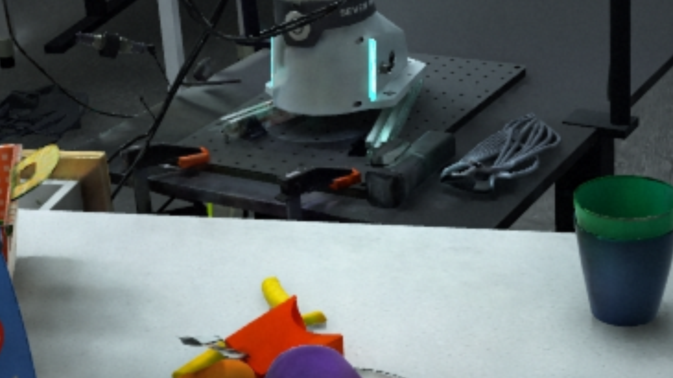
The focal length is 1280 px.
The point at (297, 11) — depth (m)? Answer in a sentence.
In this image, the depth of the point at (297, 11) is roughly 1.52m.

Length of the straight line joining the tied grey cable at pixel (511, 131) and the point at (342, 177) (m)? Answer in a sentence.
The distance of the tied grey cable at pixel (511, 131) from the point at (342, 177) is about 0.24m.

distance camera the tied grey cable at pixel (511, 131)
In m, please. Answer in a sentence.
The tied grey cable at pixel (511, 131) is at a depth of 1.57m.

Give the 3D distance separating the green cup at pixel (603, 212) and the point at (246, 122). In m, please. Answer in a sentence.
The real-world distance between the green cup at pixel (603, 212) and the point at (246, 122) is approximately 0.71m.

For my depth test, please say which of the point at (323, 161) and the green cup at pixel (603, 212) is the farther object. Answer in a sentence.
For the point at (323, 161) versus the green cup at pixel (603, 212), the deeper object is the point at (323, 161).

